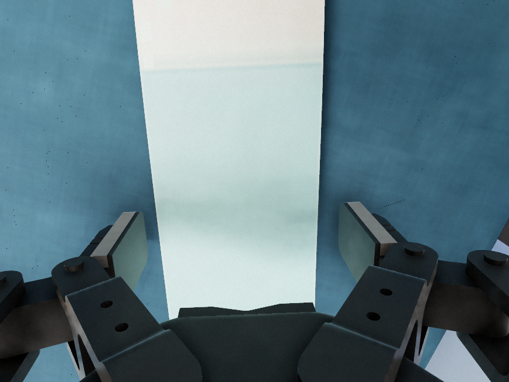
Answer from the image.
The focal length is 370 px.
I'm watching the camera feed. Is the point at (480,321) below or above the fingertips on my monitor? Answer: Below.
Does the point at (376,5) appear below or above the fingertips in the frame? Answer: Above.
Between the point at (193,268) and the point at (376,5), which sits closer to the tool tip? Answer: The point at (193,268).
